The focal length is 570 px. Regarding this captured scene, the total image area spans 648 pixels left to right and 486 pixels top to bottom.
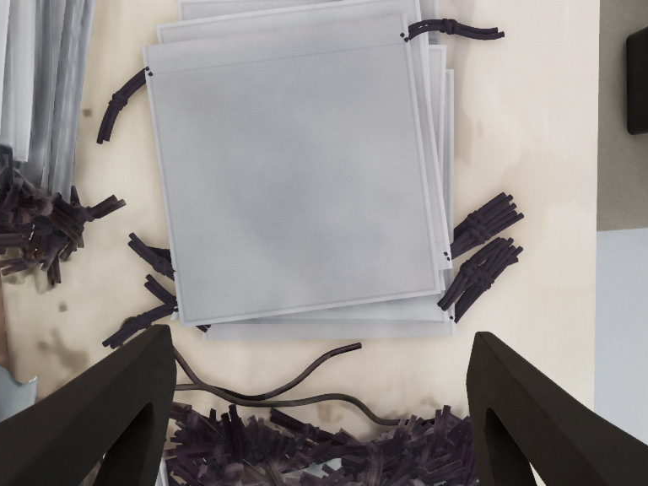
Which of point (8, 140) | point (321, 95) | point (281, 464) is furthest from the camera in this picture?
point (321, 95)

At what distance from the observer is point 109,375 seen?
0.283 feet

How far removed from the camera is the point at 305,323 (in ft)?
1.189

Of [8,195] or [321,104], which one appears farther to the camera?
[321,104]

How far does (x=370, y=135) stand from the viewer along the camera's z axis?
34.2 cm

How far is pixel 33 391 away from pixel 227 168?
0.157 m

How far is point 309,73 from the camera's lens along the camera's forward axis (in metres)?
0.341

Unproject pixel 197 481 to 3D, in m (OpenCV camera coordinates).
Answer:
(-0.062, 0.118, 0.283)

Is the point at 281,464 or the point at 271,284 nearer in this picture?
the point at 281,464

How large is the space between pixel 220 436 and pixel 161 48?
0.740ft

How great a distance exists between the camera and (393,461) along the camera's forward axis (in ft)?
0.987

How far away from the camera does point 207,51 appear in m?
0.342

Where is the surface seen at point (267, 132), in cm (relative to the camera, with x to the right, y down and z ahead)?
(-3.4, -6.6, 34.3)

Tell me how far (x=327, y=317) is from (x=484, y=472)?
258 millimetres

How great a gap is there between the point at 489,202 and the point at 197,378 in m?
0.219

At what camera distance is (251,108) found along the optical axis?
13.51 inches

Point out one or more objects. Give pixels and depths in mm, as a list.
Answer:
- black cord (231, 398): 369 mm

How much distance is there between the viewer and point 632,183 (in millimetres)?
907
